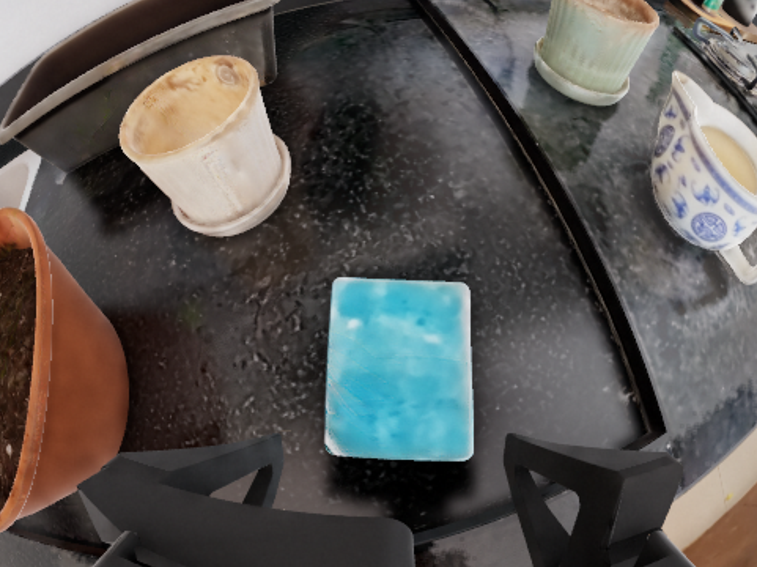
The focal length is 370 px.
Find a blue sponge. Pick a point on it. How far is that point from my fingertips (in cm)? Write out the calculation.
Where the fingertips would meet: at (393, 453), depth: about 12.9 cm
Blue sponge: at (376, 389), depth: about 18.5 cm
Forward = object depth - fingertip depth = 18.5 - 12.9 = 5.6 cm
Right of the fingertips: about -0.9 cm
Down from the fingertips: about -0.6 cm
Total distance = sqrt(forward^2 + right^2 + down^2) = sqrt(5.6^2 + (-0.9)^2 + (-0.6)^2) = 5.7 cm
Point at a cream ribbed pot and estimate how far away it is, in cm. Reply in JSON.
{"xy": [181, 150], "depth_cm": 16.9}
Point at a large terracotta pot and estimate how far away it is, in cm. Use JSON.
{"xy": [32, 344], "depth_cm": 13.7}
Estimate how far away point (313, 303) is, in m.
0.233
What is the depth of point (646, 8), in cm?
22.5
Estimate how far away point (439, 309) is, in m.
0.206
